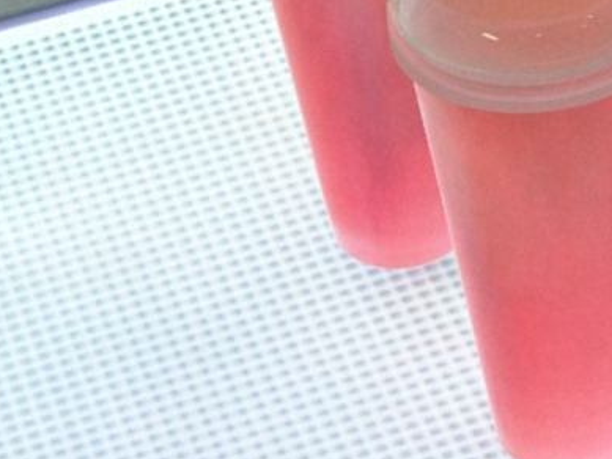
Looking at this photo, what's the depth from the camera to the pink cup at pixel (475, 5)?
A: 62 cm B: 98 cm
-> B
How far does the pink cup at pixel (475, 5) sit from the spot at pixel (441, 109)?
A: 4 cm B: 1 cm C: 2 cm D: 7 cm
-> A
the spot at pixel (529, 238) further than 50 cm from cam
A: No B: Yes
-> B
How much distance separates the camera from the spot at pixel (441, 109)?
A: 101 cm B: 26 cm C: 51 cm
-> A
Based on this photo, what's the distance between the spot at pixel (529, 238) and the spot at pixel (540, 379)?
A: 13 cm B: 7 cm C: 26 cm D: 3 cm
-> B
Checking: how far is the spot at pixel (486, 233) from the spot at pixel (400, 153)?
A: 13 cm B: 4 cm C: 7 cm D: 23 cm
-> A
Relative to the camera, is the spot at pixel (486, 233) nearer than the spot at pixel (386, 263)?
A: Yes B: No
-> A
